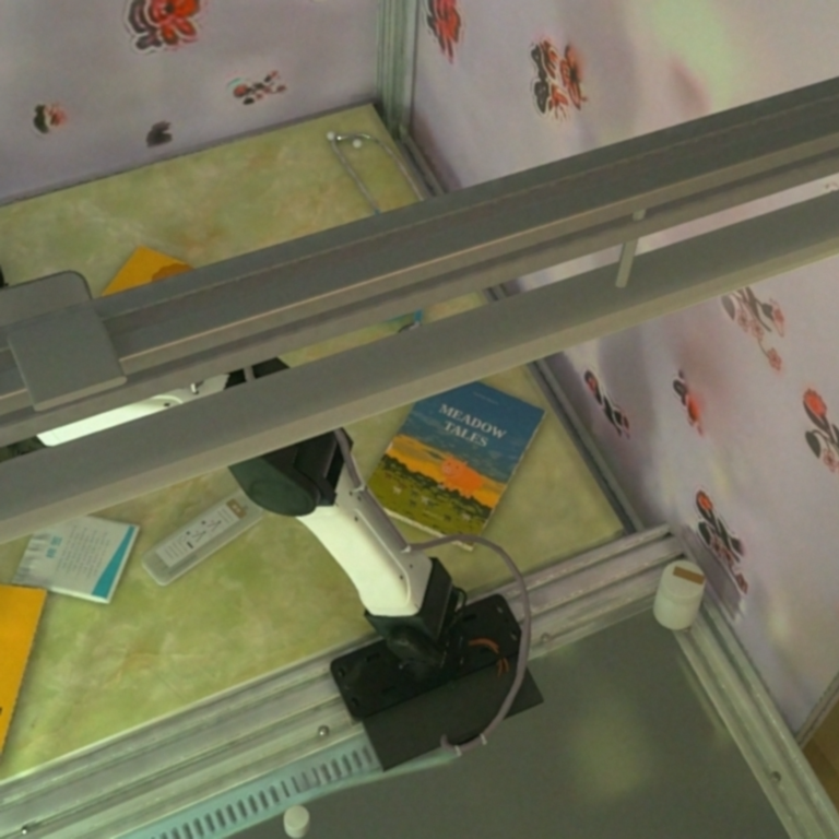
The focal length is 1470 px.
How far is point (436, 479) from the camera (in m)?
1.655
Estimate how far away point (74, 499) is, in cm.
56.1
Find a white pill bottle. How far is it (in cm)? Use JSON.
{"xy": [681, 615], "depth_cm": 156.8}
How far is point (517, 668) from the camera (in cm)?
154.2
